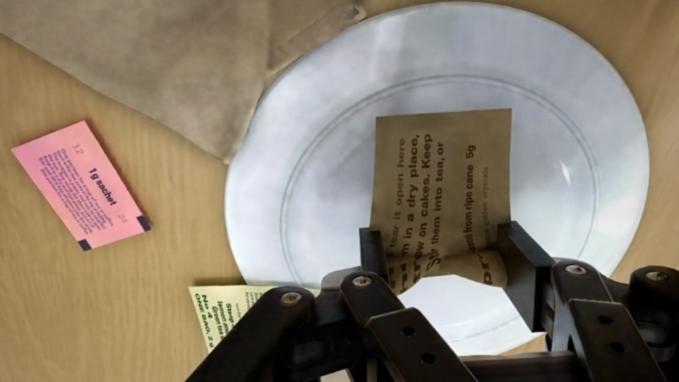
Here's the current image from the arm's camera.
the pink packet seen at column 63, row 182 L/R of the gripper: Left.
Cam view up-or-down from the gripper axis for the pink packet seen at column 63, row 182: Up.
